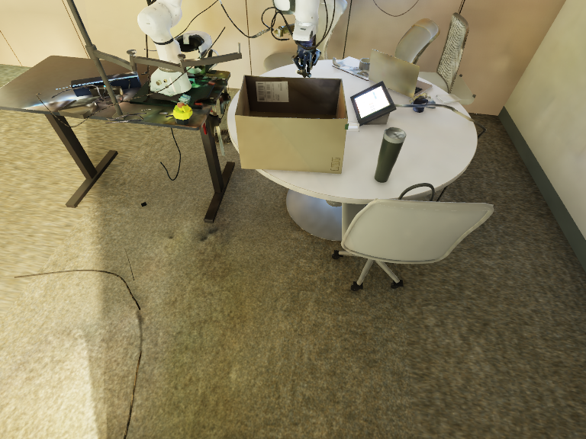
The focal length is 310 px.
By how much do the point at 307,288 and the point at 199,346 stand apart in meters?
0.65

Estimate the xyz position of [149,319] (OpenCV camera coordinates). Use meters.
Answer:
(-0.769, 0.540, 1.680)

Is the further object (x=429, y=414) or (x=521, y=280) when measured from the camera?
(x=521, y=280)

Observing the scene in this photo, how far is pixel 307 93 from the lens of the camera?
1487 millimetres

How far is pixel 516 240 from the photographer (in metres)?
2.10

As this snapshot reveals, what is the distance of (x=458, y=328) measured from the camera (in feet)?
5.56

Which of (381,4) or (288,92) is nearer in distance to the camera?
(288,92)

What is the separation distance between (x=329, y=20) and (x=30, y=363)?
2.98m

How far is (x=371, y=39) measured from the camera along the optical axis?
2770mm

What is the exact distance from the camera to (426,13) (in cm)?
256.3

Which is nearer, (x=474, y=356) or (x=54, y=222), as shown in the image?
(x=474, y=356)

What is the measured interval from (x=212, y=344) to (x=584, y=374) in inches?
73.58

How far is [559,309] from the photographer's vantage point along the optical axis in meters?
1.78

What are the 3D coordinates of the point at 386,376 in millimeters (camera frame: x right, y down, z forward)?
(457, 767, 1528)

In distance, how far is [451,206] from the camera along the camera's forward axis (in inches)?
38.35

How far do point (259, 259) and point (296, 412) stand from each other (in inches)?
33.51

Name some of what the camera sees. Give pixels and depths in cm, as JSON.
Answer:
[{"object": "chair", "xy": [389, 227], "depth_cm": 117.7}, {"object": "black tablet", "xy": [375, 99], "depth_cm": 169.1}, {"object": "silver laptop", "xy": [406, 82], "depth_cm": 180.2}, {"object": "cardboard box", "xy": [297, 120], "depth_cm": 121.8}, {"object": "stop button", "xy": [185, 111], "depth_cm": 149.5}, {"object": "dark tumbler", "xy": [393, 145], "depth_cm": 120.8}]

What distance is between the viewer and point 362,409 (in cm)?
143.3
